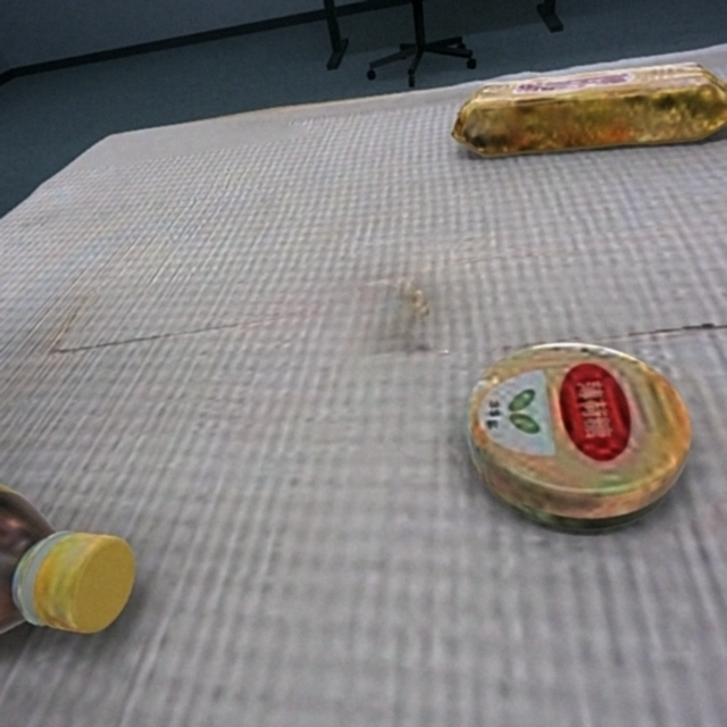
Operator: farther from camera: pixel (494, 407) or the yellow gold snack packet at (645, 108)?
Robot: yellow gold snack packet at (645, 108)
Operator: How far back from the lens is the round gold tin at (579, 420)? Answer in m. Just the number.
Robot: 0.204
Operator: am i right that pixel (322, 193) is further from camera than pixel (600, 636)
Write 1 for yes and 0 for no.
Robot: 1
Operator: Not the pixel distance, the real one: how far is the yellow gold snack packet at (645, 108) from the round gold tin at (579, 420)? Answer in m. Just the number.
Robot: 0.294
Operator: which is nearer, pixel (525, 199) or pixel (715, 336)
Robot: pixel (715, 336)
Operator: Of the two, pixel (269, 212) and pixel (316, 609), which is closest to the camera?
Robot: pixel (316, 609)
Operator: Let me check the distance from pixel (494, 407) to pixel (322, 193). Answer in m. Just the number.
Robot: 0.287
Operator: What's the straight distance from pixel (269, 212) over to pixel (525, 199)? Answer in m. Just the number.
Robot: 0.192
